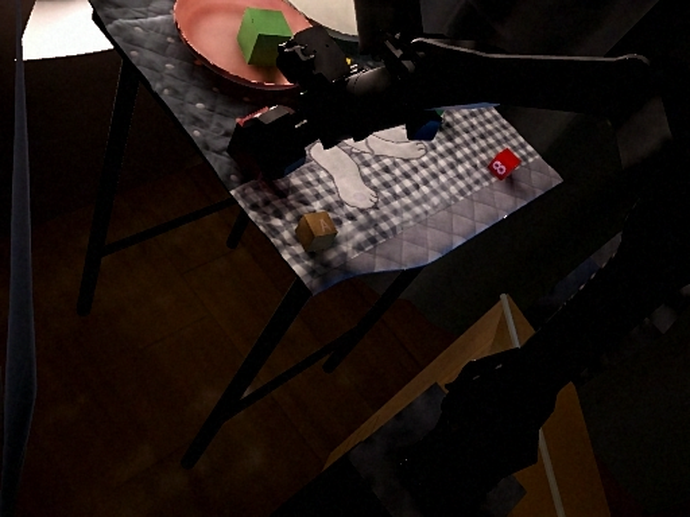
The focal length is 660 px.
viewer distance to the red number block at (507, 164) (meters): 0.920
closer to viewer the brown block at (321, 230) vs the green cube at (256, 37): brown block
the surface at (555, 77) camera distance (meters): 0.443
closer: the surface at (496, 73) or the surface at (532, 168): surface at (496, 73)
